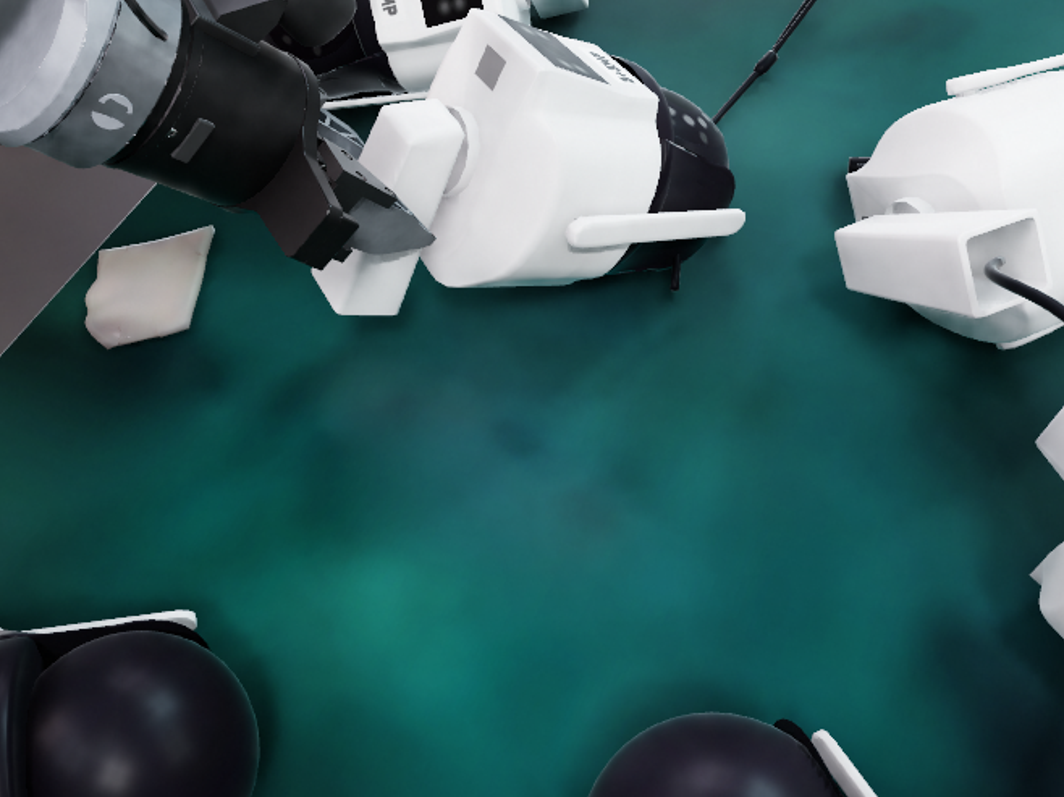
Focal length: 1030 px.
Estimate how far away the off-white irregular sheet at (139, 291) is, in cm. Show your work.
Real size ≈ 7.3 cm
Edge pixels: (85, 304), (203, 277)
Size in pixels = √((203 - 85)² + (304 - 277)²) = 121 px
Depth = focal length · real size / size in pixels = 1030 · 7.3 / 121 = 62.1 cm
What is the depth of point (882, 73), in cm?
64.0
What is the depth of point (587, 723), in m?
0.428
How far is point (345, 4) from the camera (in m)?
0.379
